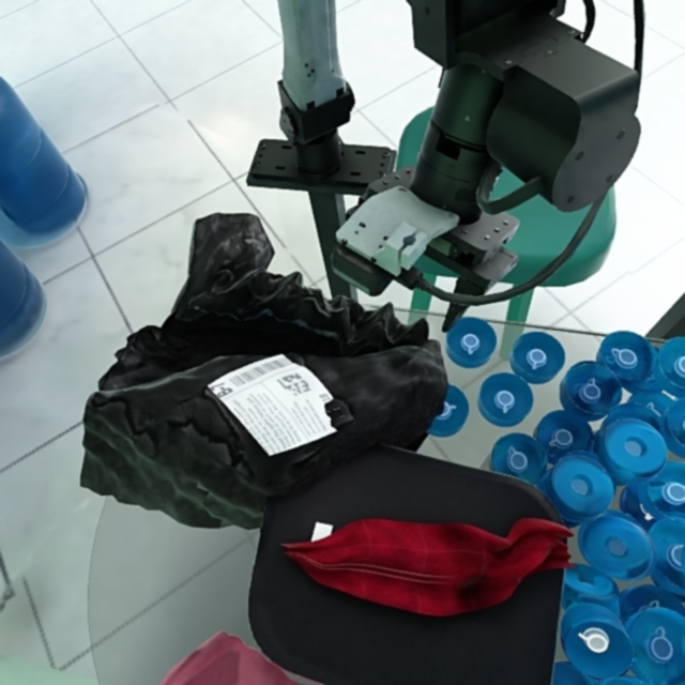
[request] quick q: the black plastic bag @ column 269, row 351 farther from cam than the red cloth @ column 407, row 556?
A) Yes
B) No
[reply] A)
[request] Say how far the black plastic bag @ column 269, row 351 is from the blue cap @ column 462, row 344.
A) 23.2 centimeters
B) 55.9 centimeters
C) 36.0 centimeters
D) 86.8 centimeters
[reply] A)
[request] Check which of the point at column 216, row 394 and the blue cap @ column 462, row 344 is farther from the camera.
A) the blue cap @ column 462, row 344
B) the point at column 216, row 394
[reply] A)
[request] Need the farther of the point at column 325, row 188 and the point at column 454, row 603 from the camera.
A) the point at column 325, row 188
B) the point at column 454, row 603
[reply] A)
[request] Find the distance between the point at column 571, row 62 and the camera.
A) 26.8 centimeters
B) 47.7 centimeters
[reply] A)
[request] which one is more distant the point at column 393, row 374 or the point at column 384, row 565
A) the point at column 393, row 374
B) the point at column 384, row 565
[reply] A)
